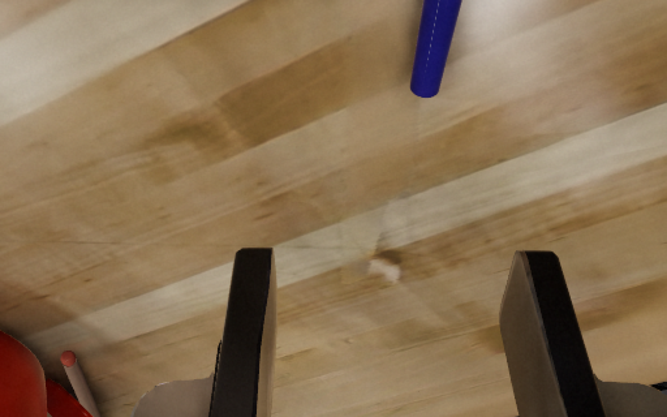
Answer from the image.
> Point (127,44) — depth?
Around 22.8 centimetres
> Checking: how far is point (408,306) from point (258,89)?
Around 14.4 centimetres
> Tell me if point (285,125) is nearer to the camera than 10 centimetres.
No
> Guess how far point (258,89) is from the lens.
Around 24.1 centimetres
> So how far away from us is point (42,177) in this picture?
Around 27.1 centimetres
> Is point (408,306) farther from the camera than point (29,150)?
Yes
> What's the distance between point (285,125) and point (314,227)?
Around 5.6 centimetres
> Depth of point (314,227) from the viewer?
Around 29.2 centimetres
